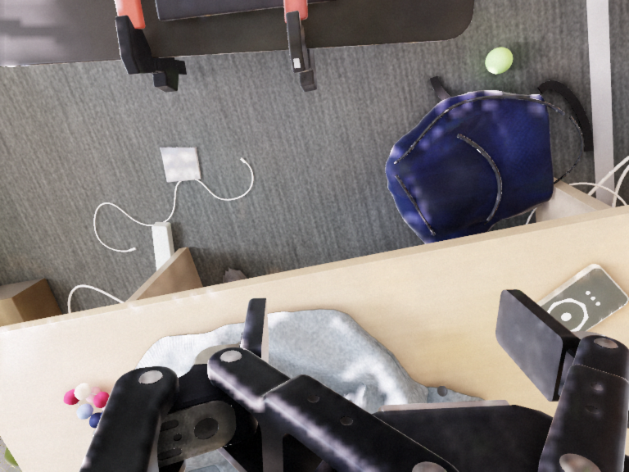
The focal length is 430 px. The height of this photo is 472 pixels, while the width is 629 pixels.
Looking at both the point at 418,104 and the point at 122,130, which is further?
the point at 122,130

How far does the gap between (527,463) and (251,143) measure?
126.0 centimetres

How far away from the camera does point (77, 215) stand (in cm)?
141.1

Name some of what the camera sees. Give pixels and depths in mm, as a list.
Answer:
- dark bag (504, 152): 1066 mm
- flat white square (176, 166): 1317 mm
- green ball (498, 59): 1088 mm

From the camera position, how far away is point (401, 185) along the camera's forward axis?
112.7 cm

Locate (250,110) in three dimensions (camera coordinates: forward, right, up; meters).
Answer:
(1.246, -0.185, 0.361)

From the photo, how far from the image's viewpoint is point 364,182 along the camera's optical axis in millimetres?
1291

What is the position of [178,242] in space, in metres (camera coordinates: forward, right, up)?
(1.413, -0.444, -0.020)

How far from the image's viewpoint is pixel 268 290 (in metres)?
0.623

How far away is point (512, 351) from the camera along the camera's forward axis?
153 mm

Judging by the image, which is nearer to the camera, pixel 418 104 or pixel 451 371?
pixel 451 371

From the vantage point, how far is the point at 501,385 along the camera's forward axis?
0.645 m

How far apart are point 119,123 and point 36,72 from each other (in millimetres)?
267

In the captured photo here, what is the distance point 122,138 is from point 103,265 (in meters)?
0.446

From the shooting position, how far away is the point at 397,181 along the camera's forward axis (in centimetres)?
116.1

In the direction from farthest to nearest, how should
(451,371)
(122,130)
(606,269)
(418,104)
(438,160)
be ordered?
(122,130) > (418,104) > (438,160) > (451,371) > (606,269)

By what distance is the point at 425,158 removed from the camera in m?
1.111

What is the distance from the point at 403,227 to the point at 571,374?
1.252 metres
